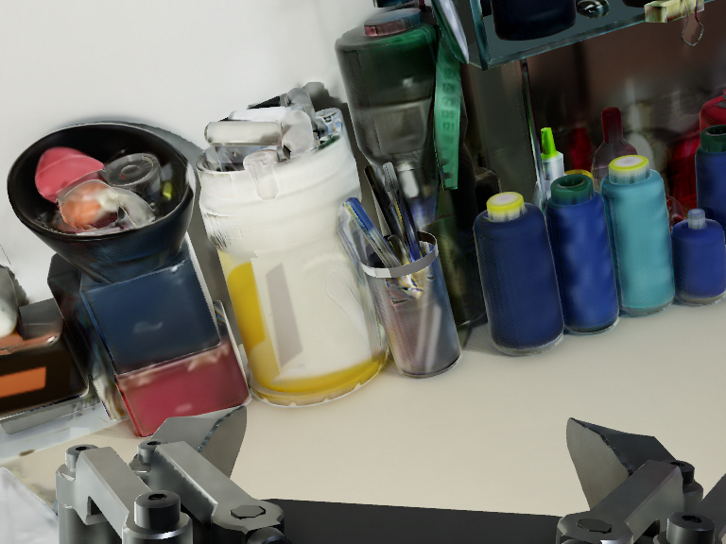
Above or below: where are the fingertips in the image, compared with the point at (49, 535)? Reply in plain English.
In the image, the fingertips are above the point at (49, 535).
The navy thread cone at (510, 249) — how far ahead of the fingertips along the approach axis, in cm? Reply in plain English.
34.4 centimeters or so.
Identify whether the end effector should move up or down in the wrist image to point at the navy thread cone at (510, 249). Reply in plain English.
Up, as the camera sees it.
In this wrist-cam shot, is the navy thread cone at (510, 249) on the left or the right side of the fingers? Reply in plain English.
That's right.
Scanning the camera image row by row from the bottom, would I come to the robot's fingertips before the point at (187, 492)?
No.
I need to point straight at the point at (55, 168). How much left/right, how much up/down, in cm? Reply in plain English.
The offset is 24.0 centimeters left and 6.5 centimeters up.
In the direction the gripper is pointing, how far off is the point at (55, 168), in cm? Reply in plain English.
Around 36.1 centimeters forward.
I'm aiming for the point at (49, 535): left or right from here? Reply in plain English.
Hmm, left.
